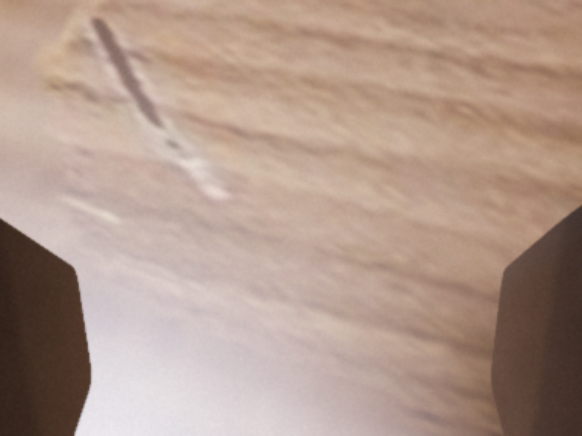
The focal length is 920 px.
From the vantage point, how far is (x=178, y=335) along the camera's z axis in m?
0.139

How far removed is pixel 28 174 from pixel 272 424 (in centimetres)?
5.6

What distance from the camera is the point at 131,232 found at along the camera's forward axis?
0.471 ft

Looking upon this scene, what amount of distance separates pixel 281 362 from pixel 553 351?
0.081m

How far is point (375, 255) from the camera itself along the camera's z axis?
0.449ft

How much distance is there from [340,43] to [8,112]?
0.182ft

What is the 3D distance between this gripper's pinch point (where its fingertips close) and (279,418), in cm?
6.2

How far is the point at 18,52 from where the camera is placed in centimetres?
15.3

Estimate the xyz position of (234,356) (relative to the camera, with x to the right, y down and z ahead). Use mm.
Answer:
(-8, 21, 137)

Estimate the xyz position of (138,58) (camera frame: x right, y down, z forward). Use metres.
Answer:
(-0.025, -0.026, 0.150)

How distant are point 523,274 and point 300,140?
0.263 ft

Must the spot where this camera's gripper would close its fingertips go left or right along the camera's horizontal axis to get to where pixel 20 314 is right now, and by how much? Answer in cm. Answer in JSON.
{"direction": "left", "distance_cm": 1.8}

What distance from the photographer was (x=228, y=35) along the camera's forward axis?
0.486ft

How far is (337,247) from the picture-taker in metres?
0.138

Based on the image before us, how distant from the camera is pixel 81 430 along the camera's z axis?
5.44 inches

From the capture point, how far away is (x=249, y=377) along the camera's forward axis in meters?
0.136

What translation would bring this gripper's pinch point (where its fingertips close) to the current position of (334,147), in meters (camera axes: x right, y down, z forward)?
(0.007, -0.019, 0.065)

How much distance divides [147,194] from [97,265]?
14 millimetres

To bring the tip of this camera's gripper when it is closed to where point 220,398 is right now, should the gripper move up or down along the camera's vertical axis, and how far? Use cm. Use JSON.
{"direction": "down", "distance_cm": 1.8}

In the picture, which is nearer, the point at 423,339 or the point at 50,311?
the point at 50,311

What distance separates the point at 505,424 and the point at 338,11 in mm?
90

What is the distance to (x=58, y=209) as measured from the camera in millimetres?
146

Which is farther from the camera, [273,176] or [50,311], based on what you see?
[273,176]

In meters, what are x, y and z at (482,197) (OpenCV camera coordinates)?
(0.029, -0.003, 0.136)
